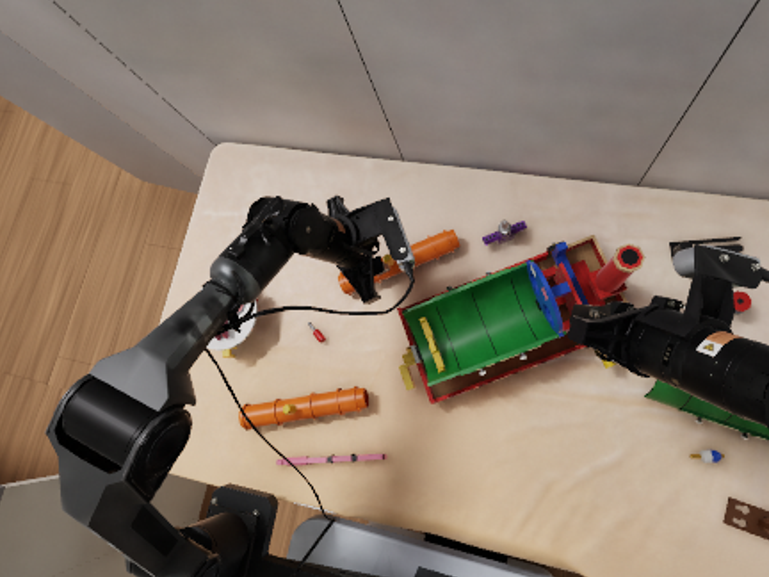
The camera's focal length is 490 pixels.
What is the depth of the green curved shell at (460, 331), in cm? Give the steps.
Real span ≈ 19.6 cm
Edges: (415, 349), (538, 302)
Span in pixels = √((538 − 415)² + (349 − 302)²) = 132 px
Depth = focal length × real span / span in pixels = 490 × 19.6 / 132 = 72.8 cm
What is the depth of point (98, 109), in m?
1.215
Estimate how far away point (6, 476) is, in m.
1.689
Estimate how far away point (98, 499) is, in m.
0.404
